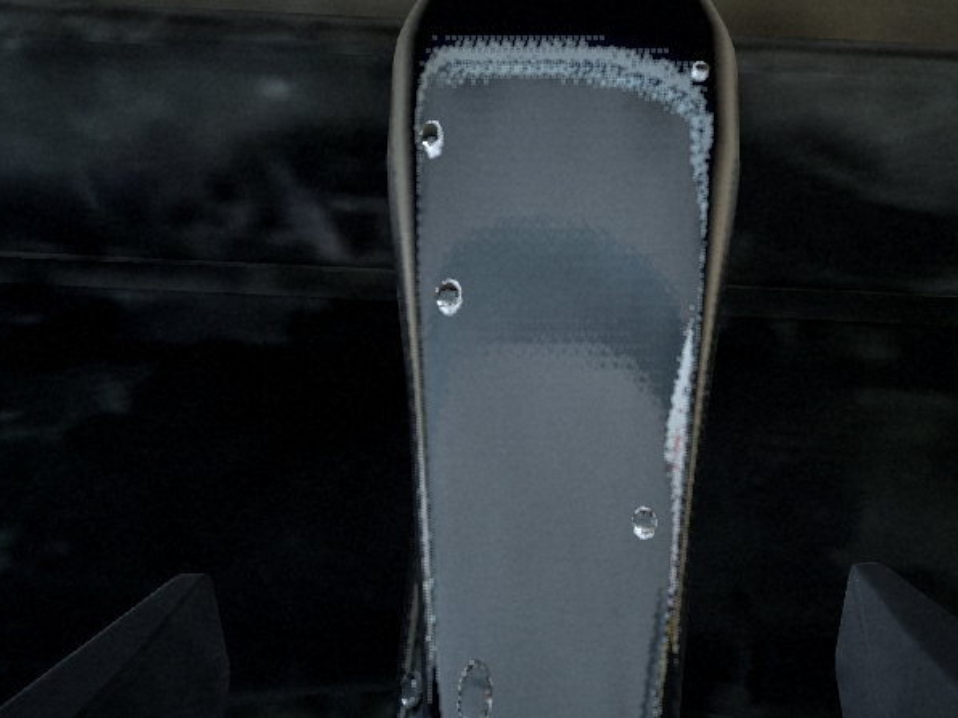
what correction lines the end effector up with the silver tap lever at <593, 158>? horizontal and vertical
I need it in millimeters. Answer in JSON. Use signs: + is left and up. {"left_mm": -8, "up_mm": 28}
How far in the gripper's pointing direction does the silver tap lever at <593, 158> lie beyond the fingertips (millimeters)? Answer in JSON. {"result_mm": 51}
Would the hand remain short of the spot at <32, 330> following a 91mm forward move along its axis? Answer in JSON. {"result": true}
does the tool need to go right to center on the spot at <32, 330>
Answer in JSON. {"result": false}
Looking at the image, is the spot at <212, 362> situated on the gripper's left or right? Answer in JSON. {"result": "left"}
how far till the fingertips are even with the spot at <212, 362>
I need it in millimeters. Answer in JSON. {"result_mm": 154}
